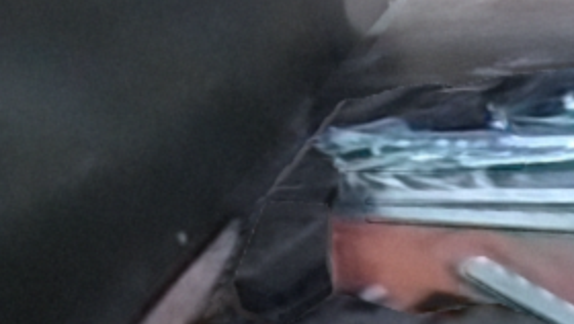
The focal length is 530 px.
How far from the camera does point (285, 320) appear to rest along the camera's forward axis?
180 millimetres

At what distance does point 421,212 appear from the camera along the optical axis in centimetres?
22.9

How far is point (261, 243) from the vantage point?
0.218 m

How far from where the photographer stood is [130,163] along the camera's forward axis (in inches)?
9.85

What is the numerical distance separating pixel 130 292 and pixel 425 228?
12.5 cm

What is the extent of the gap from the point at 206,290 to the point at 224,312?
0.96 inches

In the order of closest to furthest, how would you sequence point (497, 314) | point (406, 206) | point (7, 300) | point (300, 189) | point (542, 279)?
point (497, 314), point (542, 279), point (7, 300), point (406, 206), point (300, 189)

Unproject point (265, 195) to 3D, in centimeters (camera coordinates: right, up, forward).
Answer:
(-0.8, -1.7, 28.9)

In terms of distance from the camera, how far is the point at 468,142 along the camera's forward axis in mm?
264

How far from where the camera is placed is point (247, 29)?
341 millimetres

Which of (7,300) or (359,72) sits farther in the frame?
(359,72)

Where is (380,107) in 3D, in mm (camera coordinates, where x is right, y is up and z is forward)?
(57, 33, 314)

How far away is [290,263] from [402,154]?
112 millimetres

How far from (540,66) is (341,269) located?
0.230 metres

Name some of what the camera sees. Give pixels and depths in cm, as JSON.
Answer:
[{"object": "translucent strip", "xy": [460, 218], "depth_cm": 21.7}]

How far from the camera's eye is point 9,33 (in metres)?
0.202

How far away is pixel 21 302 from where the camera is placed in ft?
0.675

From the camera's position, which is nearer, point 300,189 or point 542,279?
point 542,279
